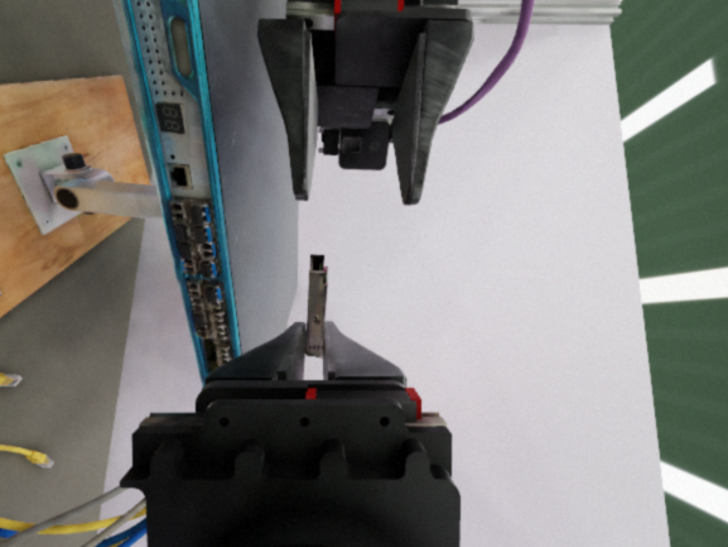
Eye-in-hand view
- For the blue cables near (143, 529) and the spot at pixel (427, 543), whose distance to the camera is larger?
- The blue cables near (143, 529)
- In the actual world, the spot at pixel (266, 201) is how far from the silver transceiver module near (316, 335)? In centimetres, please.
- Approx. 20.5 cm
- Please tell me the depth of the silver transceiver module near (316, 335) as seen from the camera. In centimetres, please.
- Approx. 16.6 cm
- Which is at less depth: the spot at pixel (570, 57) or the spot at pixel (198, 123)?
- The spot at pixel (198, 123)
- Are the camera and the spot at pixel (68, 85) separated by more than 70 cm? Reply YES or NO.
- NO
- between the spot at pixel (266, 201) and the spot at pixel (370, 178) which is further from camera
- The spot at pixel (370, 178)
- Work out how far the spot at pixel (120, 114) is from the camera's viewpoint. In centimetres, please.
- Approx. 50.8 cm
